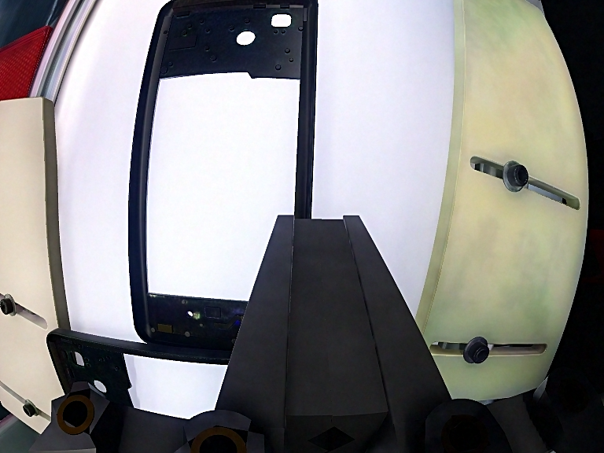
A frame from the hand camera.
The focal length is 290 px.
Lining the jaws up with the cream guide plate at 516,82 requires a translation of 10.2cm to the right and 5.9cm up.
Counting only the direction the gripper points, the cream guide plate at 516,82 is ahead of the jaw tips by 5.7cm.
The lateral offset of the spot at pixel 549,270 from the gripper fingertips is 12.2cm to the right.
Ignoring sideways offset, the spot at pixel 9,189 is ahead of the fingertips along the tool axis by 3.4cm.
